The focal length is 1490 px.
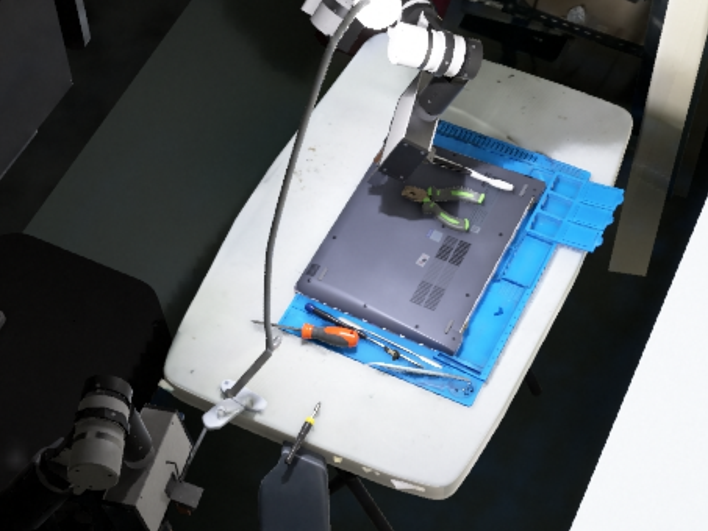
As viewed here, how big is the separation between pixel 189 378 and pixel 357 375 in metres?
0.238

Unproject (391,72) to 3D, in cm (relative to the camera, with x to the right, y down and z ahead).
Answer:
(6.2, -31.7, 246.2)

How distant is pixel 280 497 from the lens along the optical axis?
6.639ft

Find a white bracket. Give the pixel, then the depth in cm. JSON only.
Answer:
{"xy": [241, 397], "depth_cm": 208.5}

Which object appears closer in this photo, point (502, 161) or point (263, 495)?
point (263, 495)

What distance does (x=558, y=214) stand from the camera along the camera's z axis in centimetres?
228.3

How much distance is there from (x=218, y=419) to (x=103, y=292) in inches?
28.40

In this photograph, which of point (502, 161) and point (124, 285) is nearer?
point (502, 161)

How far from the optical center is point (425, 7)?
2.063 m

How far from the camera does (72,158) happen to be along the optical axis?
329.8 centimetres

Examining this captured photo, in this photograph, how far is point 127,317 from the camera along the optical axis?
266.6 centimetres

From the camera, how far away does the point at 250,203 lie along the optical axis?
2.302m

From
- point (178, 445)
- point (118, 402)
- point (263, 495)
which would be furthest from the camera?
point (263, 495)

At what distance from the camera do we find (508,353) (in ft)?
7.014

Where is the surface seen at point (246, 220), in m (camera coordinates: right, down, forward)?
(-0.165, -0.068, 2.282)

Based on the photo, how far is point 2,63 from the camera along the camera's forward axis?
6.391 feet

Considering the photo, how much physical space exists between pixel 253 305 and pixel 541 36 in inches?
58.36

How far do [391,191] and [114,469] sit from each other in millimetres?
839

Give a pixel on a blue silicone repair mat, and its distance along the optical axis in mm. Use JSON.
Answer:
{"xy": [574, 206], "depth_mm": 2278}
